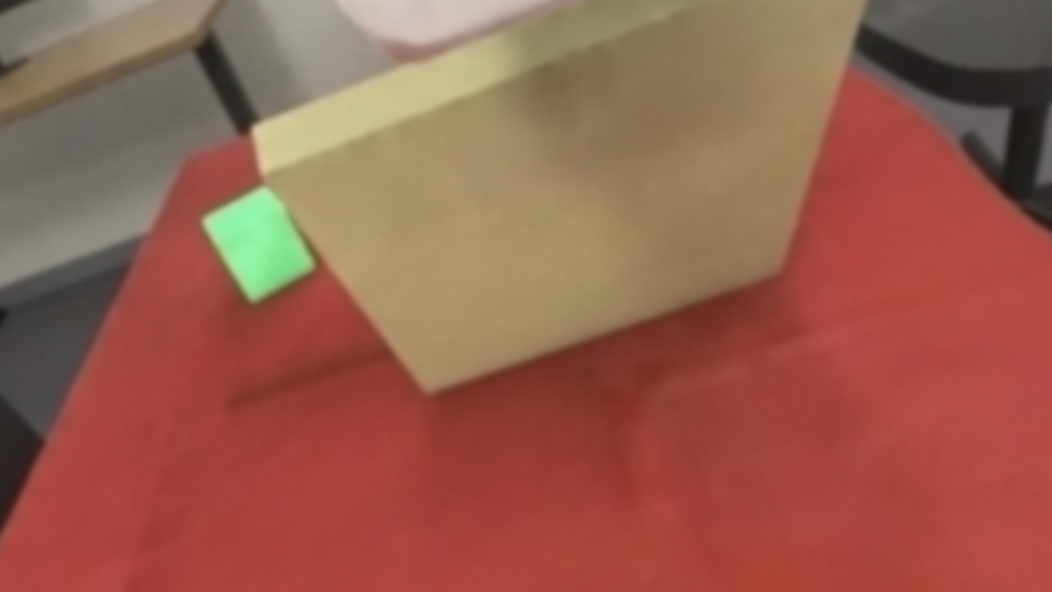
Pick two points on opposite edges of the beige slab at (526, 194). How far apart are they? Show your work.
Physical size ≈ 20.2 cm
Edges: (333, 271), (843, 70)
Size in pixels = √((843 - 333)² + (271 - 70)²) = 548 px
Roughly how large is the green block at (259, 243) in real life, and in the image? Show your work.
Physical size ≈ 7.5 cm
Edges: (237, 202), (282, 284)
Size in pixels = √((282 - 237)² + (284 - 202)²) = 94 px
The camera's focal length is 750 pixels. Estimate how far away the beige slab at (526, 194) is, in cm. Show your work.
Distance = focal length × physical size / size in pixels = 750 × 20.2 / 548 = 27.6 cm
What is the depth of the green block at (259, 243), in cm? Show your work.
Distance = focal length × physical size / size in pixels = 750 × 7.5 / 94 = 59.8 cm
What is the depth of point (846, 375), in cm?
34.7
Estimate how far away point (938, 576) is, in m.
0.27
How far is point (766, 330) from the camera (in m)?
0.39
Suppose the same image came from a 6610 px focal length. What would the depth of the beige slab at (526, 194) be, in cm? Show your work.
Distance = focal length × physical size / size in pixels = 6610 × 20.2 / 548 = 243.7 cm
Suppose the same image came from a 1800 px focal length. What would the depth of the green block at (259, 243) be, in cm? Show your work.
Distance = focal length × physical size / size in pixels = 1800 × 7.5 / 94 = 143.6 cm
